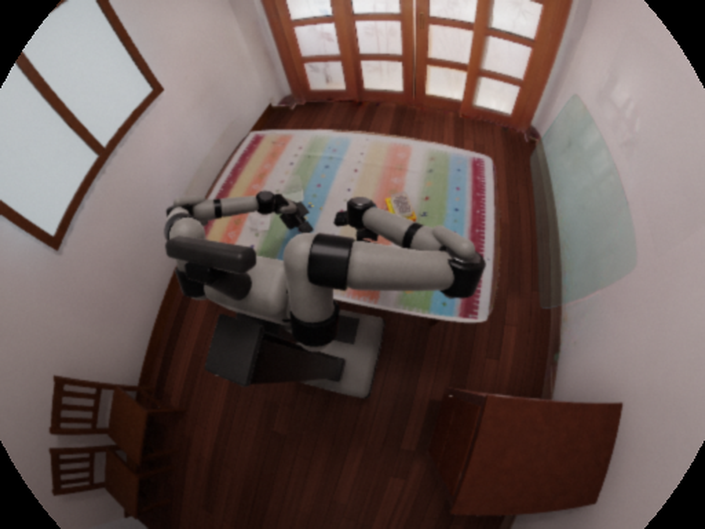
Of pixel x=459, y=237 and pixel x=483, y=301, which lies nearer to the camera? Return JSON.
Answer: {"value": "pixel x=459, y=237"}
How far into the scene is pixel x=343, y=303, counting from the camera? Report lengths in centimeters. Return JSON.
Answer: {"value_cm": 175.4}
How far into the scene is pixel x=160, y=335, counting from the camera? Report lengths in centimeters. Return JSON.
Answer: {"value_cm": 179.5}
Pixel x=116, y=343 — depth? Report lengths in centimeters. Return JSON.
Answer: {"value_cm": 136.3}
